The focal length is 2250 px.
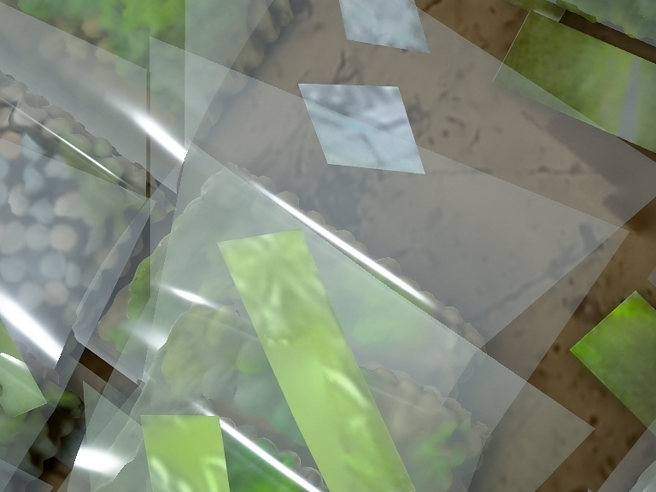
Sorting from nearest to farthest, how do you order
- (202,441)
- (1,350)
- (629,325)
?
(202,441) → (1,350) → (629,325)

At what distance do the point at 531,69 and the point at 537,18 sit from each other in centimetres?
1.5

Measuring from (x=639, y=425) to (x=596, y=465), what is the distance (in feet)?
0.05

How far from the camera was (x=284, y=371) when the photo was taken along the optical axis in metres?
0.50

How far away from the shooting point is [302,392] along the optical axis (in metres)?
0.50

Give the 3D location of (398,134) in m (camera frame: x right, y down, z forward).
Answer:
(0.015, -0.024, 0.493)

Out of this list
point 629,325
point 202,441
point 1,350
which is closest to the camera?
point 202,441

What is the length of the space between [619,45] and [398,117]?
11.9cm

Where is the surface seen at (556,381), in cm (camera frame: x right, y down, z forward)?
(5.7, 3.4, 55.9)

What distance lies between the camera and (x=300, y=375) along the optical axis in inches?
19.70

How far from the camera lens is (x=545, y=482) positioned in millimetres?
550

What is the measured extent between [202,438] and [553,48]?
6.73 inches

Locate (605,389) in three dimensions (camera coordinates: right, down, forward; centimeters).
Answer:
(6.9, 3.5, 55.8)

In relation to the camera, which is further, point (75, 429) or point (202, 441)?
point (75, 429)

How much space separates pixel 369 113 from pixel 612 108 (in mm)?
110

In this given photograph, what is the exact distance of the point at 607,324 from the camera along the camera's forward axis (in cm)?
56.1

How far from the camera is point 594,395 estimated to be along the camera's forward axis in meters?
0.56

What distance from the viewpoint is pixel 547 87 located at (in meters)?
0.58

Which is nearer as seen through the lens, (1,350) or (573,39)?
(1,350)

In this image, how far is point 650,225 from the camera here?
0.57m

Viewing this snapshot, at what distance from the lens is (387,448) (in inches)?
19.52

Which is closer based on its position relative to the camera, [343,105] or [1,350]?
[343,105]
